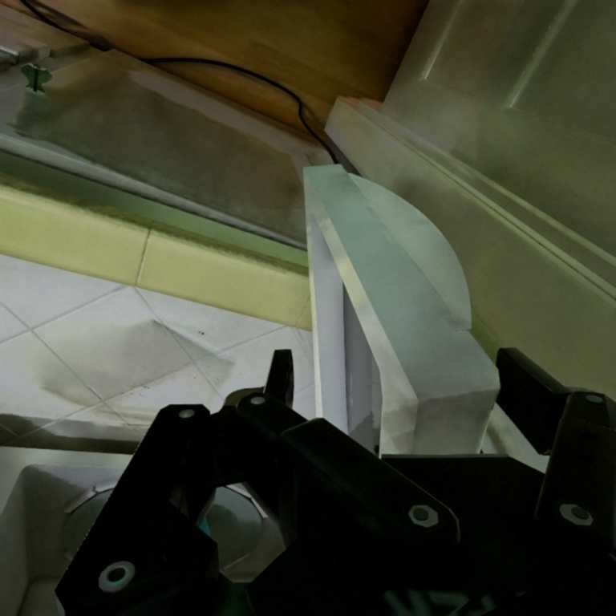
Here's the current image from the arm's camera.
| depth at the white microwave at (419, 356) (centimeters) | 14 |
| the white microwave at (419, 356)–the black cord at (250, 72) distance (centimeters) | 114 |
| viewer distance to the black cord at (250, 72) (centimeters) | 108 |
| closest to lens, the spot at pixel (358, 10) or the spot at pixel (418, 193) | spot at pixel (418, 193) |
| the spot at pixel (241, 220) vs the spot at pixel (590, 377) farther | spot at pixel (241, 220) |
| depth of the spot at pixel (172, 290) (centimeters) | 38 |
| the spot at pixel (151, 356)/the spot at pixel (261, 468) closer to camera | spot at pixel (261, 468) |
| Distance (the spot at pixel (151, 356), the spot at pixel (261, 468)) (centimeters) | 34 |
